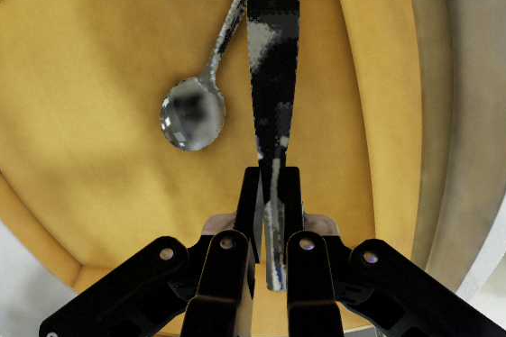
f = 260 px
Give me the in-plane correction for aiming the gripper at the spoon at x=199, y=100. left by 51 mm, up by 17 mm
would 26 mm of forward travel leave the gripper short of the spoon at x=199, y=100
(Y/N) Y
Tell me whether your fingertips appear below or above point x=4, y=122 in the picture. below
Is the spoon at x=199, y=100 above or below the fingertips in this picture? above
